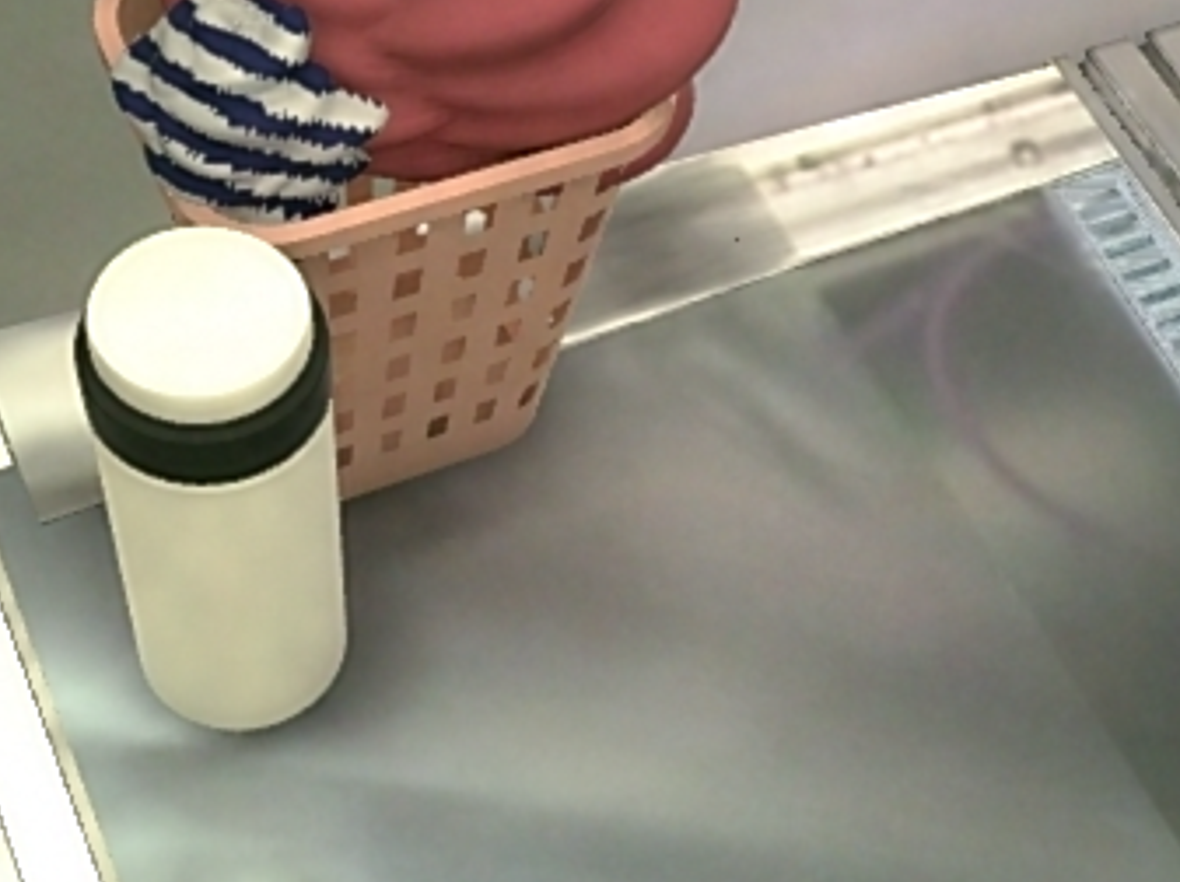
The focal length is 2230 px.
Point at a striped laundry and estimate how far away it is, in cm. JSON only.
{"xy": [236, 162], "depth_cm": 58.2}
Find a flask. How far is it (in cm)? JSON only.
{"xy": [232, 530], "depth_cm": 59.9}
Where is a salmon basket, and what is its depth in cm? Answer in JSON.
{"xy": [407, 302], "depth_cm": 65.5}
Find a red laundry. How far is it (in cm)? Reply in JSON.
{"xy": [502, 5], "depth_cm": 58.8}
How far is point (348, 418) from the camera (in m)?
0.763
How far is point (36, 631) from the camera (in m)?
0.707
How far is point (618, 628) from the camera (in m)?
0.736
